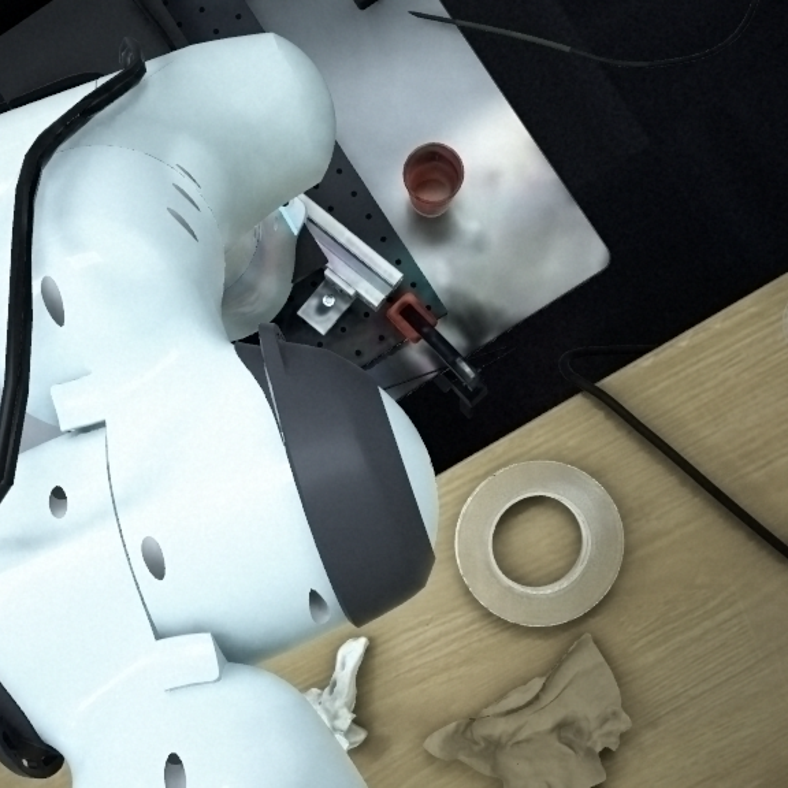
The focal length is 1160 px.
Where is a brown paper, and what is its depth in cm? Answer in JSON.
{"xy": [520, 731], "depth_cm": 93.6}
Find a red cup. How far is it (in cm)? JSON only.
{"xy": [432, 197], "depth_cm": 108.2}
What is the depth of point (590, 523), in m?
0.923
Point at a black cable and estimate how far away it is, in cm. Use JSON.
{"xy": [624, 348], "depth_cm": 104.9}
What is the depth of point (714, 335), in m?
0.950
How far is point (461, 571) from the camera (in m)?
0.933
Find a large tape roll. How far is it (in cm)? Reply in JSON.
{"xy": [597, 550], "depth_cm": 92.1}
